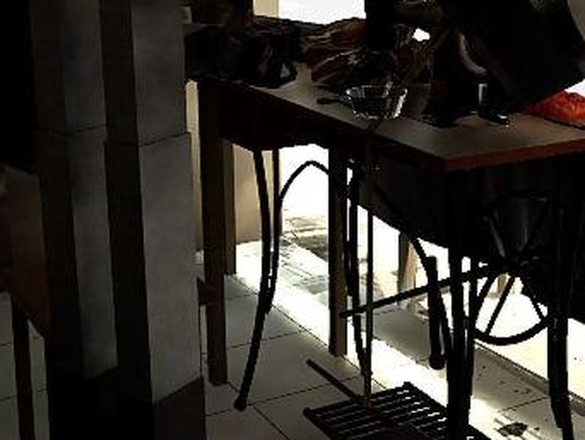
nearer item, the beige measuring tape located at [366, 192] vs pixel [108, 262]	Pixel [108, 262].
nearer item, pixel [555, 41] vs pixel [11, 255]	Pixel [555, 41].
nearer item, pixel [242, 12] vs pixel [147, 72]	Pixel [147, 72].
nearer item, pixel [491, 297] vs pixel [248, 98]	Pixel [248, 98].
pixel [108, 262] distance from pixel [248, 98]	0.93 m.
